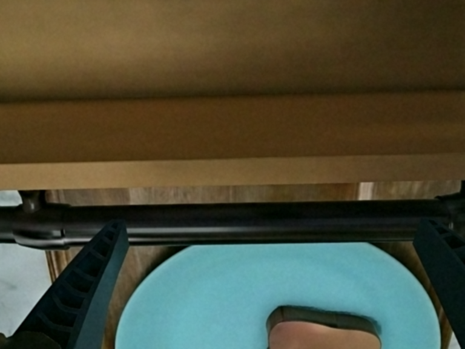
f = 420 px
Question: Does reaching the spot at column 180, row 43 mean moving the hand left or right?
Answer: left

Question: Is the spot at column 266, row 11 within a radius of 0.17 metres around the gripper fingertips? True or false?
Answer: true

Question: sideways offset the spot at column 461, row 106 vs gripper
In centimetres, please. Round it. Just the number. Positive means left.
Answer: -11

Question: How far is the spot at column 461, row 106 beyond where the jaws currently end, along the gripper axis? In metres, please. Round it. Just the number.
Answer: 0.09

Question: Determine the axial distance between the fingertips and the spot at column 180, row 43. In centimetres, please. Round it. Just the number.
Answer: 13

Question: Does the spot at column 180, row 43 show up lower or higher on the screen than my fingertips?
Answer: higher

